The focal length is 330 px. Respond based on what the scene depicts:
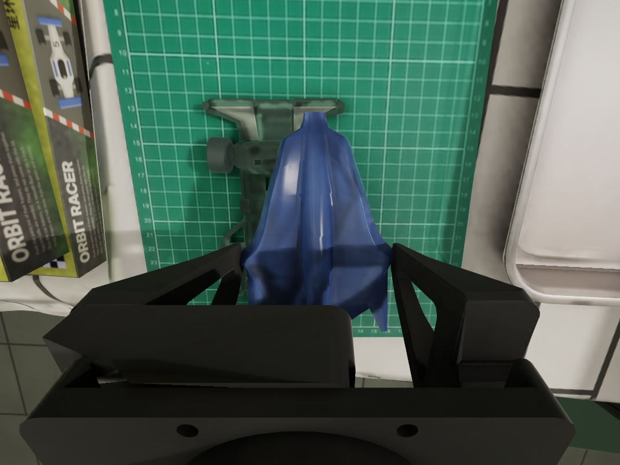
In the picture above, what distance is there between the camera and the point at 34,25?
0.188 meters

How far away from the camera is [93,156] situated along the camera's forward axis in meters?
0.241

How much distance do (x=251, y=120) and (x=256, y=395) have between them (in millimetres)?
167

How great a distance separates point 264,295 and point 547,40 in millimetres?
218

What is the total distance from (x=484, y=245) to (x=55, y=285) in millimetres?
341

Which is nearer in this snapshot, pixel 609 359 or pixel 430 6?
pixel 430 6

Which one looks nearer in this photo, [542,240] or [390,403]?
[390,403]

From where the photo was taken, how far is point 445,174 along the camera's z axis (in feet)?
0.686

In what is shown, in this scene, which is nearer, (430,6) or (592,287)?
(430,6)

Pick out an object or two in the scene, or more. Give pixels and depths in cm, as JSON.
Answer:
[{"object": "grey wheel", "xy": [221, 158], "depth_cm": 19.1}, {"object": "blue body shell", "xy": [287, 253], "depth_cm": 15.9}]

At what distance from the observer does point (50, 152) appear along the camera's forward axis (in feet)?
0.683

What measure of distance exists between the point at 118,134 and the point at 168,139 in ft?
0.105

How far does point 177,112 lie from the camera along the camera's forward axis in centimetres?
20.4

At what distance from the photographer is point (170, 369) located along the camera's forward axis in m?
0.072

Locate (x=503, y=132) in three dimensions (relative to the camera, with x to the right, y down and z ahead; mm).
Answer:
(124, -64, 202)

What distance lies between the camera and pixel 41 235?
0.210m

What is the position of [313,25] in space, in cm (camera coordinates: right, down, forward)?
(0.2, -11.9, 18.6)

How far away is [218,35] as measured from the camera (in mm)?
190
